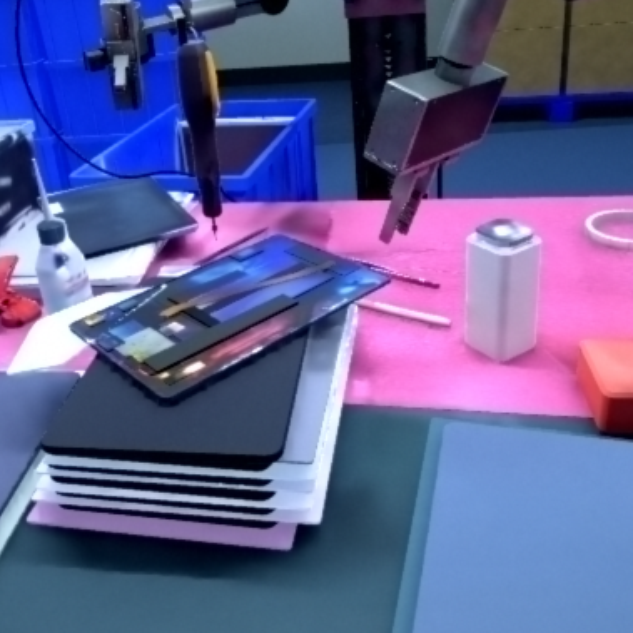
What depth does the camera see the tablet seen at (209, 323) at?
24 inches
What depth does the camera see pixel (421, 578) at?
19 inches
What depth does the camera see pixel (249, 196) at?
59 inches
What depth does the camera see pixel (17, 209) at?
40 inches
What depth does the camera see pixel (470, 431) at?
23 inches
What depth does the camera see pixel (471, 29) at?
26 inches
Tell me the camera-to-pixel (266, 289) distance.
26 inches
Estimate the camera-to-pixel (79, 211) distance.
39 inches
